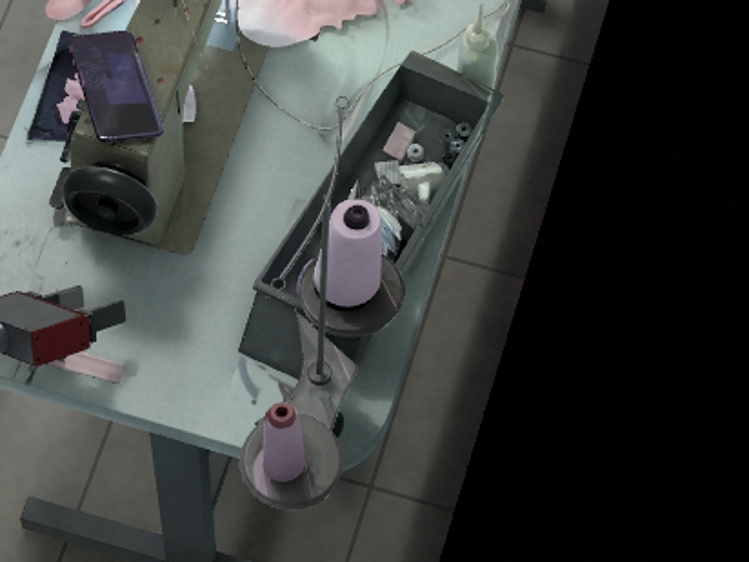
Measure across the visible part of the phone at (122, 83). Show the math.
Real span ≈ 8.2 cm
Endpoints: (83, 96), (147, 76)
Span in the image = √((147 − 83)² + (96 − 76)²) = 67 px
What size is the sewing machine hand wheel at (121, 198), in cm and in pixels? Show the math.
Real span ≈ 11.9 cm
Endpoints: (61, 198), (155, 198)
Span in the image = 155 − 61 = 94 px
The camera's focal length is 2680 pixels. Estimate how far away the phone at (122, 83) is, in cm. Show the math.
Distance from the camera = focal length × real span ÷ span in the image = 2680 × 8.2 ÷ 67 = 328.0 cm
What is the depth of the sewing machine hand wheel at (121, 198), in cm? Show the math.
Distance from the camera = focal length × real span ÷ span in the image = 2680 × 11.9 ÷ 94 = 339.3 cm
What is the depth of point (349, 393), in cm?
338.6
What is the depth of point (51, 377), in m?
3.408
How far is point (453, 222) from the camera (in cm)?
435.8
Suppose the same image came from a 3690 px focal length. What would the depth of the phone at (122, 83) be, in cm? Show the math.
Distance from the camera = focal length × real span ÷ span in the image = 3690 × 8.2 ÷ 67 = 451.6 cm
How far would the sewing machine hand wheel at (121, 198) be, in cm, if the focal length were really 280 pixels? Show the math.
Distance from the camera = focal length × real span ÷ span in the image = 280 × 11.9 ÷ 94 = 35.4 cm
